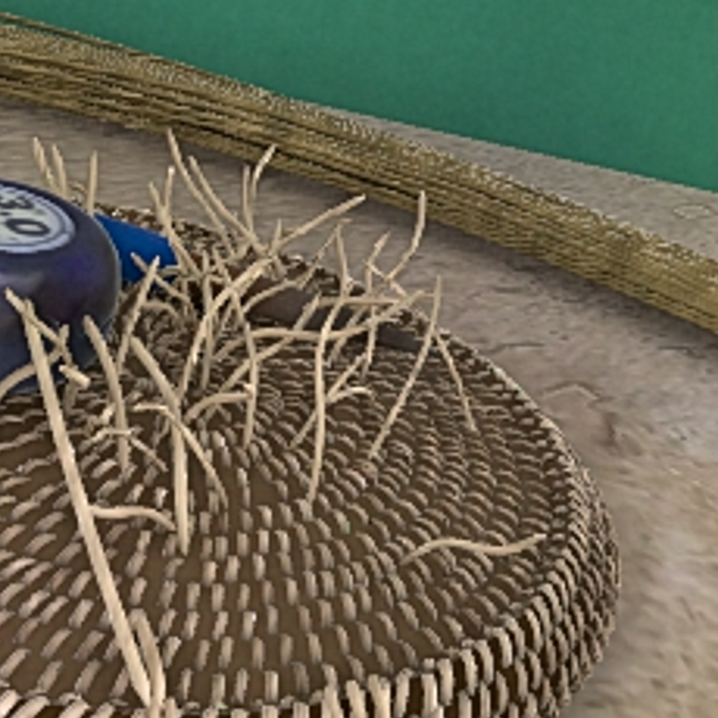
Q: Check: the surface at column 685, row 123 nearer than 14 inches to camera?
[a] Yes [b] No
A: [b] No
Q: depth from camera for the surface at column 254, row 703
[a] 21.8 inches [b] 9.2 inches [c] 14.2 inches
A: [b] 9.2 inches
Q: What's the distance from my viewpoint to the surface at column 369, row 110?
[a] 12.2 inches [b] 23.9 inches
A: [b] 23.9 inches
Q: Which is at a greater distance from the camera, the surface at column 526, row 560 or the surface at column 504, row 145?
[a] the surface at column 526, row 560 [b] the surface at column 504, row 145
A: [b] the surface at column 504, row 145
